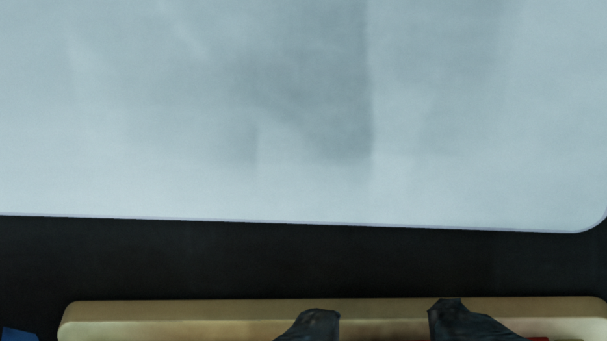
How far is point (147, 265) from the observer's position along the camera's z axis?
8.05 inches

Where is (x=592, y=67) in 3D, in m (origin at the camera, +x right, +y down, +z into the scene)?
(0.060, -0.022, 0.161)

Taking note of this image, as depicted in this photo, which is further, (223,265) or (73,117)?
(223,265)

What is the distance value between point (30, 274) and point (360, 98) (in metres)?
0.10

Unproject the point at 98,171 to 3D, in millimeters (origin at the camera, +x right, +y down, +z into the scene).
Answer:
(-47, 0, 180)

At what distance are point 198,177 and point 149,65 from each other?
1.19 inches

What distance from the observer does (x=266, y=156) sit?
17.6 centimetres

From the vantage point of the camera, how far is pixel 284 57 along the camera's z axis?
0.16 meters

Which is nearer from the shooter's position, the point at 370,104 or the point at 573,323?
the point at 370,104

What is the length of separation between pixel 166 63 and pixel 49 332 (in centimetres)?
10.0

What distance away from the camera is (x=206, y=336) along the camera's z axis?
0.21 metres

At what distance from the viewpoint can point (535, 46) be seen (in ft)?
0.52

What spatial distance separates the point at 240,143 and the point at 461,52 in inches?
2.05

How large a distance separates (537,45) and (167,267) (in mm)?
109

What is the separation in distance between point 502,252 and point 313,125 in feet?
0.21

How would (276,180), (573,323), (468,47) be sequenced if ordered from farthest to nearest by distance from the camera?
(573,323) → (276,180) → (468,47)

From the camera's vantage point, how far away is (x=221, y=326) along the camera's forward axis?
0.20 m

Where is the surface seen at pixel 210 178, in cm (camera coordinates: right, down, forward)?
(-2.1, 0.2, 18.0)

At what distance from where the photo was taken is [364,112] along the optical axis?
0.17m

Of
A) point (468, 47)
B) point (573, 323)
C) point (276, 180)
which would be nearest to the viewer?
point (468, 47)

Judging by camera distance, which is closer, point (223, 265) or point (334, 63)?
point (334, 63)

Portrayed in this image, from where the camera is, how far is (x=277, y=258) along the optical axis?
202mm

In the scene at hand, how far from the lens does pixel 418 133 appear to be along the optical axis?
17.2 centimetres
